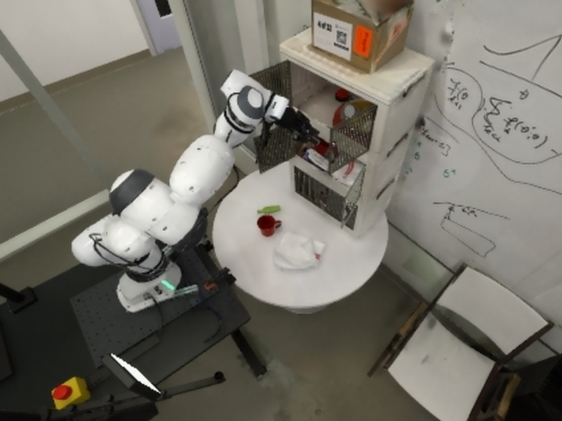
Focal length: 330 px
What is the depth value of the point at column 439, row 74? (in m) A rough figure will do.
1.1m
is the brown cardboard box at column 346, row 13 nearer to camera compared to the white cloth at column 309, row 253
Yes
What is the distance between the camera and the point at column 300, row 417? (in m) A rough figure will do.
1.8m
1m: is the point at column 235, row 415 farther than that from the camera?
Yes
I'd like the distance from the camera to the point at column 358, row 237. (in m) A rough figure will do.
1.6m
